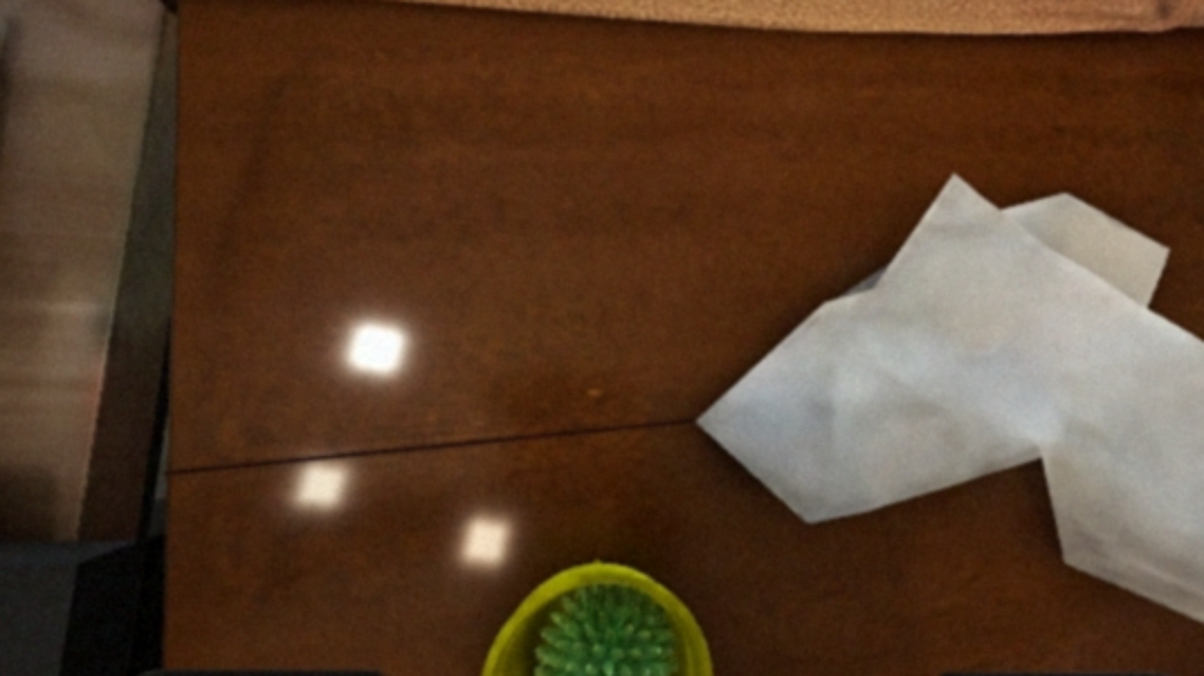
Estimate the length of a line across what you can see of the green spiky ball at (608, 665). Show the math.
Actual size ≈ 3.8 cm
Opposite edges: (539, 665), (678, 665)
Apparent size = 678 − 539 = 139 px
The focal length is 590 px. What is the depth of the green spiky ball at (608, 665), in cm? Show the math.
Distance = focal length × actual size ÷ apparent size = 590 × 3.8 ÷ 139 = 16.1 cm
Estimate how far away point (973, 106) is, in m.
0.238
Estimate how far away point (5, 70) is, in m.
0.215
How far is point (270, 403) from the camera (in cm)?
17.8
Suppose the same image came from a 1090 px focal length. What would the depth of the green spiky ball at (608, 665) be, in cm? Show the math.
Distance = focal length × actual size ÷ apparent size = 1090 × 3.8 ÷ 139 = 29.8 cm
